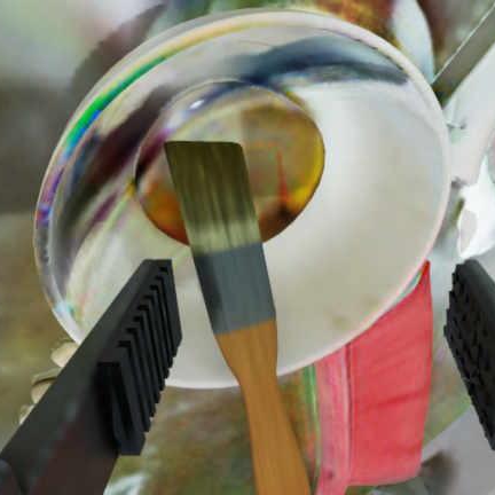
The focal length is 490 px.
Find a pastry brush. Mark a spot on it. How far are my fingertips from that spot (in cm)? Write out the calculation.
Where the fingertips would meet: pixel (310, 300), depth ~ 12.6 cm
Pastry brush: pixel (232, 236), depth ~ 20.3 cm
Ahead = object depth - fingertip depth = 20.3 - 12.6 = 7.7 cm
Right of the fingertips ~ -3.2 cm
Down from the fingertips ~ -1.8 cm
Straight-line distance = sqrt(ahead**2 + right**2 + down**2) = sqrt(7.7**2 + (-3.2)**2 + (-1.8)**2) = 8.5 cm
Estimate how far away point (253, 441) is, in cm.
20.9
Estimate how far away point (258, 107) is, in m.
0.202
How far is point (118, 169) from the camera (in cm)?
19.9
